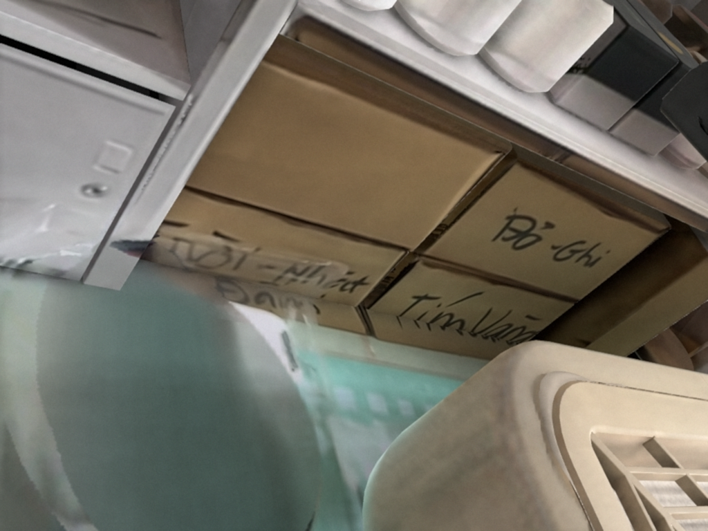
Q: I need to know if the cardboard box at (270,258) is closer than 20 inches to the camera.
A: yes
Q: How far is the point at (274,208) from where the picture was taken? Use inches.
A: 9.9
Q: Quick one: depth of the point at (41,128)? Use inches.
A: 7.3
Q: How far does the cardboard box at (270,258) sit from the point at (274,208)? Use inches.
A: 1.1
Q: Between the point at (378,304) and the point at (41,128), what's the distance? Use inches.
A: 6.8
